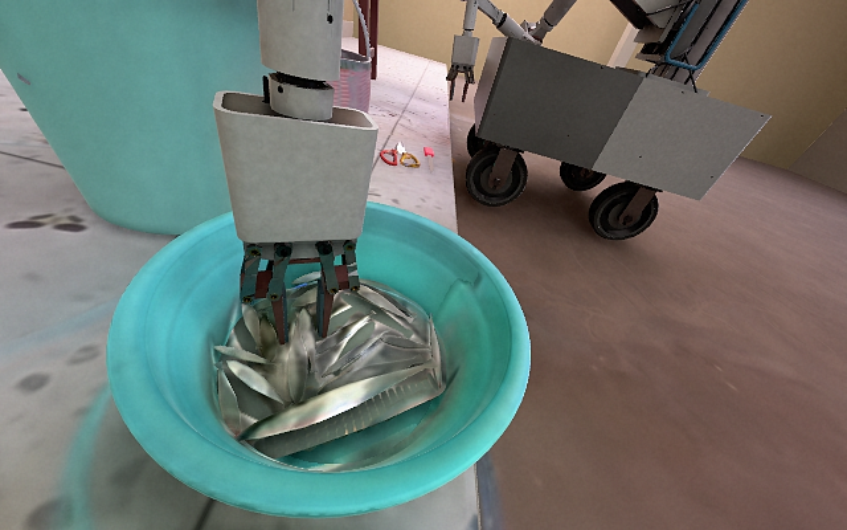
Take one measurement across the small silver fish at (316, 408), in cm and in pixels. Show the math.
Real size ≈ 17.0 cm
Edges: (237, 439), (436, 364)
Size in the image = √((436 − 237)² + (439 − 364)²) = 213 px
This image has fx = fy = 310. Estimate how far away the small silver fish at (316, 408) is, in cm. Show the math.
Depth = focal length × real size / size in the image = 310 × 17.0 / 213 = 24.7 cm
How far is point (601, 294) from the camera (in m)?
0.697
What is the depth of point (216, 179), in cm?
39.5
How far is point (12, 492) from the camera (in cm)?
20.4
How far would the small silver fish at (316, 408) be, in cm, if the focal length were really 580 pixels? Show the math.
Depth = focal length × real size / size in the image = 580 × 17.0 / 213 = 46.3 cm
